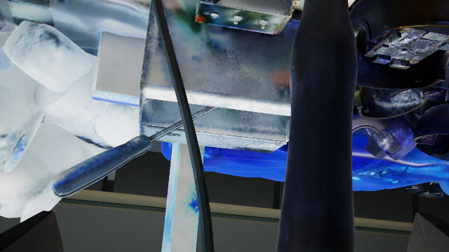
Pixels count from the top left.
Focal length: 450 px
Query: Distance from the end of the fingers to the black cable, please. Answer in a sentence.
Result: It measures 13.0 cm.
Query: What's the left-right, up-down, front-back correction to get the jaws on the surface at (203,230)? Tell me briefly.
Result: Looks like 1.2 cm left, 5.1 cm down and 5.7 cm forward.
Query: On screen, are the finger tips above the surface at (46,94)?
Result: No.
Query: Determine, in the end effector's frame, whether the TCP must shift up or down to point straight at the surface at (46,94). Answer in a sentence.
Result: In the end effector's frame, the vertical direction toward the surface at (46,94) is down.
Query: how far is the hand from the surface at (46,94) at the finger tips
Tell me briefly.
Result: Something like 40.9 cm.
